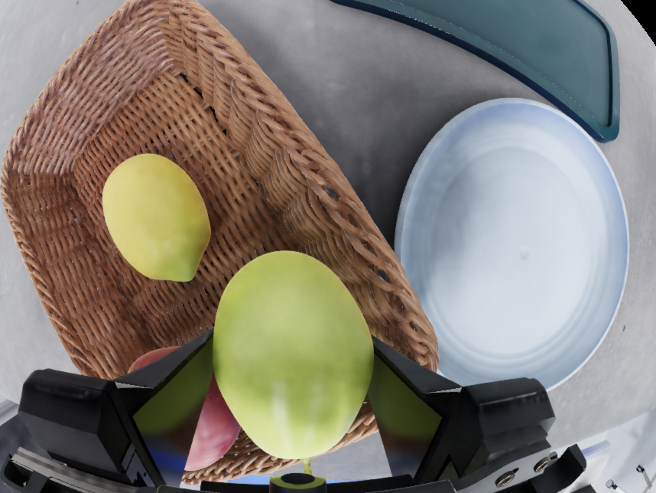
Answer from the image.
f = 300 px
the green fruit seen at (264, 346) physical width - 7 centimeters.
farther from viewpoint the yellow lemon seen at (170, 220) vs the green fruit seen at (264, 346) - The yellow lemon.
